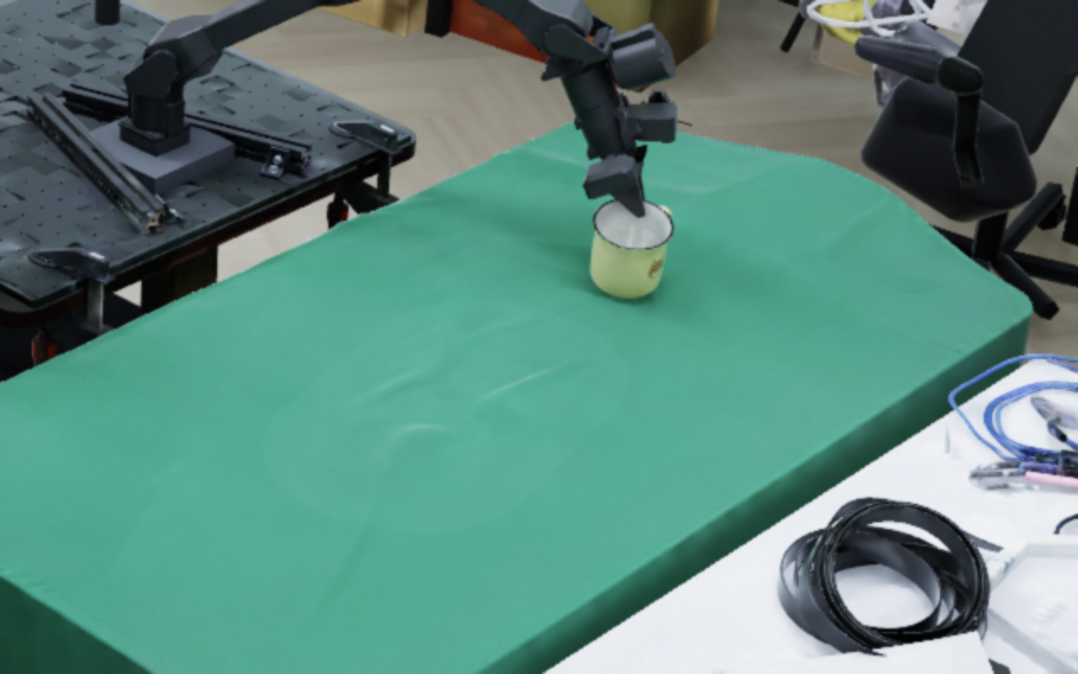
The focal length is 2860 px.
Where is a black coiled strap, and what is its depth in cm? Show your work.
Pixel: (846, 540)
Edge pixels: (781, 561), (990, 596)
Size in pixels = √((990 − 781)² + (596 − 561)²) = 212 px
True size ≈ 22.7 cm
Distance from the camera = focal length × true size ÷ size in pixels = 2860 × 22.7 ÷ 212 = 306.2 cm
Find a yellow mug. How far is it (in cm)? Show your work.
Pixel: (630, 258)
Edge pixels: (628, 297), (633, 215)
Size in pixels = √((633 − 628)² + (297 − 215)²) = 82 px
True size ≈ 10.4 cm
Distance from the camera = focal length × true size ÷ size in pixels = 2860 × 10.4 ÷ 82 = 362.7 cm
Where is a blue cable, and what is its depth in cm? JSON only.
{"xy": [1021, 450], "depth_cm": 324.5}
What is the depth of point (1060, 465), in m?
3.19
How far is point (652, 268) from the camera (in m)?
3.40
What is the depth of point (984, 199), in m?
4.45
